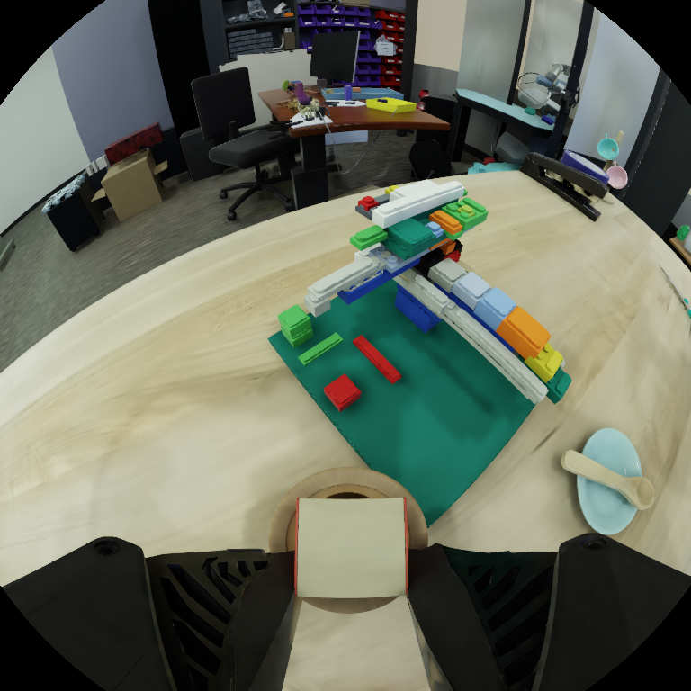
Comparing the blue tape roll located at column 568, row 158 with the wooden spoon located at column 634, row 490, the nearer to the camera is the wooden spoon.
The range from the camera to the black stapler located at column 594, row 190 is 30.0 centimetres.
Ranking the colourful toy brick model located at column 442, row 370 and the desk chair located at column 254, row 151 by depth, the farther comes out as the desk chair.
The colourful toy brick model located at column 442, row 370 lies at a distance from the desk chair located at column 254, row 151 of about 179.0 centimetres.
